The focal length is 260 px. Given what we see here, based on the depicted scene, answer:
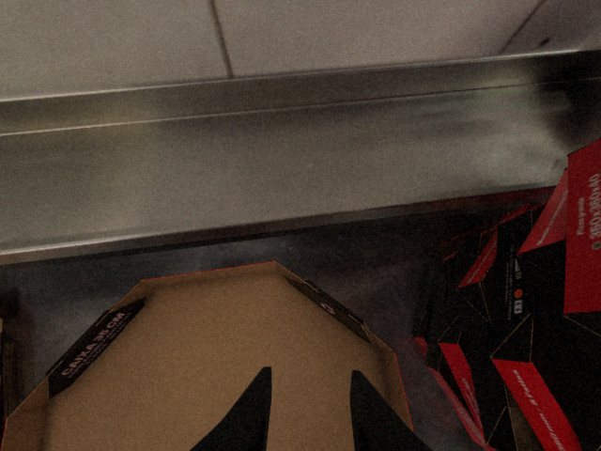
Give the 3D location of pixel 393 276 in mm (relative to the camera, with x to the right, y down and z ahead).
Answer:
(159, 87, 446)

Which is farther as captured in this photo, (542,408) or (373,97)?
(373,97)

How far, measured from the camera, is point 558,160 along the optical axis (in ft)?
1.091

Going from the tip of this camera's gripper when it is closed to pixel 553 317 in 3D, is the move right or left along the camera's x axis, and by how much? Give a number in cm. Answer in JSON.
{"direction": "right", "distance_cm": 18.7}

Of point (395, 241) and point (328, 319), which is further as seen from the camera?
point (395, 241)

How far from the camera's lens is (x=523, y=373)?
0.209 metres

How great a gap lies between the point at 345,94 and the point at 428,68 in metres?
0.107

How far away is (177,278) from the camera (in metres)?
0.290

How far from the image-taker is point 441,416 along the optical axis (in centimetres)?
38.7

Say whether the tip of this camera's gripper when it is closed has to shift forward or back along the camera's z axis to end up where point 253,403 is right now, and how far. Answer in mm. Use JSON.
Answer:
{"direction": "back", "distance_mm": 26}

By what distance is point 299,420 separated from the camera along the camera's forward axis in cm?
27.0

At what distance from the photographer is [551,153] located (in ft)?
1.104

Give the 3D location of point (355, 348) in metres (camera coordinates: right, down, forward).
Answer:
(0.061, 0.137, 0.294)

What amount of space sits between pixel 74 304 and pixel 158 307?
22.9 cm

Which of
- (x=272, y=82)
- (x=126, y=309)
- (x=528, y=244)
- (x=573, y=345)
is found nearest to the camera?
(x=573, y=345)

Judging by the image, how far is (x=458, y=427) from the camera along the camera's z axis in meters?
0.383

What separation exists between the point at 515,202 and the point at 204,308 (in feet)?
1.743

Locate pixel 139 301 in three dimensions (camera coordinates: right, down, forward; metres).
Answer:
(-0.179, 0.084, 0.292)

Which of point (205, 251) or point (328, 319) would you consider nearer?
point (328, 319)

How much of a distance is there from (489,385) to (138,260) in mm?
500

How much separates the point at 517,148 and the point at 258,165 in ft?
1.092

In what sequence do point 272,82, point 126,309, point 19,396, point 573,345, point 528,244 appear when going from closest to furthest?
point 573,345, point 528,244, point 126,309, point 272,82, point 19,396

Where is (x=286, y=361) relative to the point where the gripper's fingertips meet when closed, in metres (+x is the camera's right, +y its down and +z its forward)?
(-0.019, 0.091, 0.191)

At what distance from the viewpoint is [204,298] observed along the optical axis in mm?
310

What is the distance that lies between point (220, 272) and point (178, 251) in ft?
0.654

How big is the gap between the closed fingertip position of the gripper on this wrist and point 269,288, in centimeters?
22.2

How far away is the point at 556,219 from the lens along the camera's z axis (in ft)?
0.744
